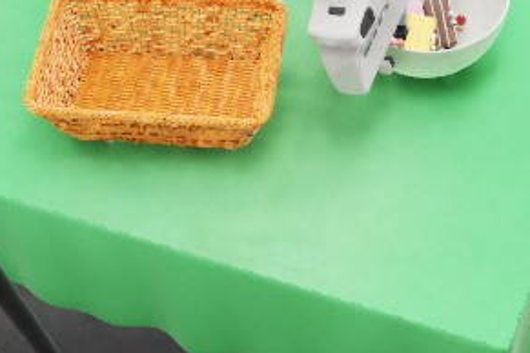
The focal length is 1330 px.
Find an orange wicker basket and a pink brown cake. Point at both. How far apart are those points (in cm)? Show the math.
Orange wicker basket: pixel (170, 99), depth: about 168.4 cm
Pink brown cake: pixel (441, 11), depth: about 169.6 cm
Offset across the image: about 36.4 cm
Depth offset = 169.6 - 168.4 = 1.2 cm
Straight-line distance = sqrt(offset across the image^2 + depth offset^2) = sqrt(36.4^2 + 1.2^2) = 36.4 cm
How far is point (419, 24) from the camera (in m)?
1.677
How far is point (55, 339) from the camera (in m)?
2.381
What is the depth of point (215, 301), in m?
1.623
